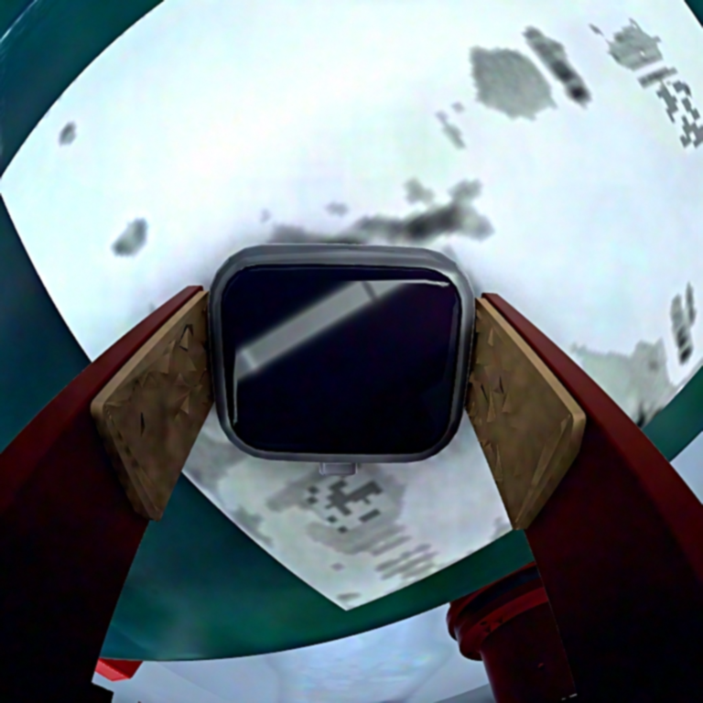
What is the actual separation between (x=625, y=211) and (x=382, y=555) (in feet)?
0.41

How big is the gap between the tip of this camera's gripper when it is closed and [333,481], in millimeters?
41

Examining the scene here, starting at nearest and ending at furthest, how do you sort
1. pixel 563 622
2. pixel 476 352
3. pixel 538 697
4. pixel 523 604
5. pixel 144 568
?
1. pixel 563 622
2. pixel 476 352
3. pixel 144 568
4. pixel 538 697
5. pixel 523 604

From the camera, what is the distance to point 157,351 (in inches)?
1.80

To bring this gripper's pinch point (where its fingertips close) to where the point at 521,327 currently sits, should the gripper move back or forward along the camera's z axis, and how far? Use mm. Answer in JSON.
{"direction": "back", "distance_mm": 19}

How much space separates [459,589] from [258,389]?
0.11 meters

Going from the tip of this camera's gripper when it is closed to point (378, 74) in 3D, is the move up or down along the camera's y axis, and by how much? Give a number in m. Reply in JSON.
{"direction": "up", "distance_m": 0.062}

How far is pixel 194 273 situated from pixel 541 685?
0.30 metres

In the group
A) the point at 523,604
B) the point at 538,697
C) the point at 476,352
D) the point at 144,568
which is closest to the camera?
the point at 476,352

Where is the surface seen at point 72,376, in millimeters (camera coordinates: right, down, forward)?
(-85, 8, 84)

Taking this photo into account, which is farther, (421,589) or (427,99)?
(421,589)

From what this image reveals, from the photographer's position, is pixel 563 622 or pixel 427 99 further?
pixel 427 99

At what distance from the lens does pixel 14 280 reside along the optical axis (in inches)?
2.97

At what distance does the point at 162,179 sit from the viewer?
0.07 m

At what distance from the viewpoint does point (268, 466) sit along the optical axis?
0.09 metres

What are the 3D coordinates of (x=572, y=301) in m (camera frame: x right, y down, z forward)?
(0.057, -0.013, 0.079)

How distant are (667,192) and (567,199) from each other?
1.74 inches

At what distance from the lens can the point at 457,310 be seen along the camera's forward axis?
0.198ft

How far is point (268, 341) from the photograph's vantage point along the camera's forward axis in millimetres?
61

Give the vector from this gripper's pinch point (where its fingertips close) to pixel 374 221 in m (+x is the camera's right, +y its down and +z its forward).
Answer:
(0.007, -0.026, 0.001)

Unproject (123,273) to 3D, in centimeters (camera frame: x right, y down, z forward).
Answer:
(-5.8, -2.0, 7.5)

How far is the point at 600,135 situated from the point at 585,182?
1.7cm

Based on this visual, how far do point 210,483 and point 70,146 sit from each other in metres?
0.11

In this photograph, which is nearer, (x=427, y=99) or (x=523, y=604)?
(x=427, y=99)

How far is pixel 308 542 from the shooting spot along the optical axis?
0.317 feet

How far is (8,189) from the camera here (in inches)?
2.57

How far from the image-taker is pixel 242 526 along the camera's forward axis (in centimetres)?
9.5
